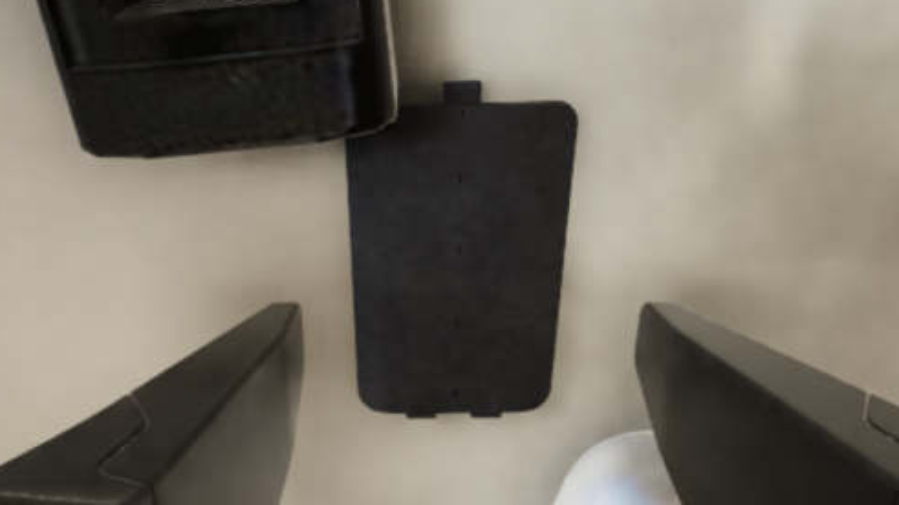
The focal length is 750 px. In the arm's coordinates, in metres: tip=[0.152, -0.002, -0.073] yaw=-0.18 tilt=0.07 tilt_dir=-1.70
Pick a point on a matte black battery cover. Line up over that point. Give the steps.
Matte black battery cover: pixel (480, 257)
Spot straight below the gripper: (462, 286)
Gap right in the picture ~ 0.003 m
Gap up in the picture ~ 0.006 m
Picture right, in the arm's axes = (cos(yaw), sin(yaw)) = (cos(-0.18), sin(-0.18)) = (0.984, -0.179)
Picture up, in the arm's axes = (-sin(yaw), cos(yaw)) = (0.179, 0.984)
Move = gap right * picture right + gap up * picture up = 0.003 * (0.984, -0.179) + 0.006 * (0.179, 0.984) = (0.004, 0.005) m
Target = tip + move = (0.152, -0.002) + (0.004, 0.005) = (0.156, 0.003) m
Distance to move = sqrt(0.004**2 + 0.005**2) = 0.006 m
Lined up already (within 0.02 m)? 0.006 < 0.02, so yes
